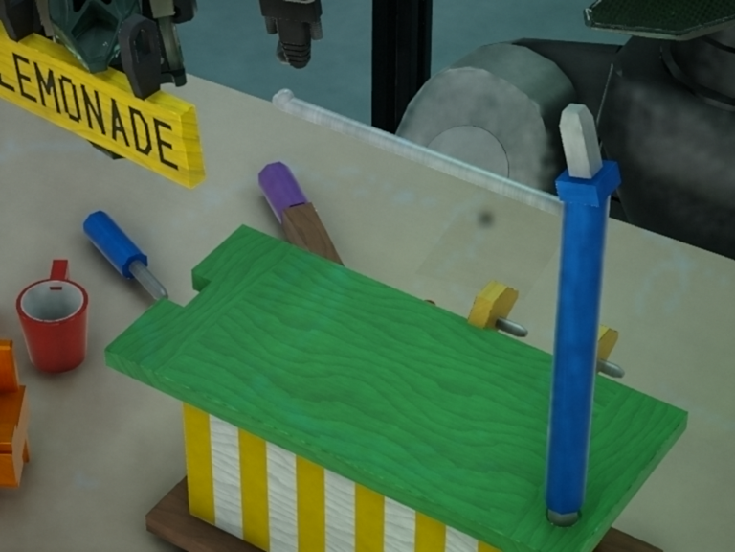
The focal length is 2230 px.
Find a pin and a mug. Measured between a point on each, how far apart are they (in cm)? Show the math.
Pin: pixel (122, 252), depth: about 91.2 cm
Mug: pixel (50, 351), depth: about 86.3 cm
Gap across the image: about 4.5 cm
Depth gap = 91.2 - 86.3 = 4.9 cm
Distance = sqrt(gap across the image^2 + depth gap^2) = sqrt(4.5^2 + 4.9^2) = 6.7 cm
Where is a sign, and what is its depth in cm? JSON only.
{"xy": [36, 81], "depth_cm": 73.2}
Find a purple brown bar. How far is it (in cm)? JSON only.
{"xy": [312, 232], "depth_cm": 92.0}
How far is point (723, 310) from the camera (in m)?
0.904
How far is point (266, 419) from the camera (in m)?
0.738
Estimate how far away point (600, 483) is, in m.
0.716
